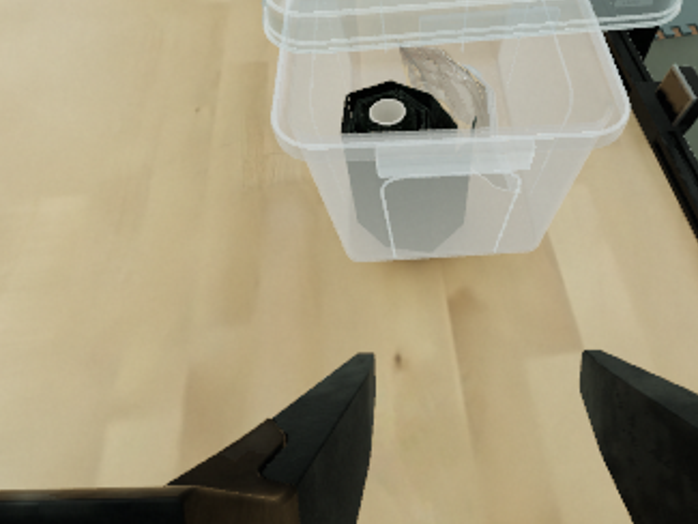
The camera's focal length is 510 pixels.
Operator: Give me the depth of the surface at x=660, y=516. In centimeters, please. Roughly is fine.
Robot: From the lens, the surface at x=660, y=516 is about 7 cm away.
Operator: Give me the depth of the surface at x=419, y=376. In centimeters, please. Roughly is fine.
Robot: From the lens, the surface at x=419, y=376 is about 33 cm away.
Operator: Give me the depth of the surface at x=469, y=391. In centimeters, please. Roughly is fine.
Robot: From the lens, the surface at x=469, y=391 is about 32 cm away.
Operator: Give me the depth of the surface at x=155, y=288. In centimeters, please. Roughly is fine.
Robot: From the lens, the surface at x=155, y=288 is about 39 cm away.
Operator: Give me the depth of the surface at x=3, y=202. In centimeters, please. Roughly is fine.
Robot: From the lens, the surface at x=3, y=202 is about 45 cm away.
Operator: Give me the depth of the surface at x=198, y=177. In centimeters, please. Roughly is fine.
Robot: From the lens, the surface at x=198, y=177 is about 44 cm away.
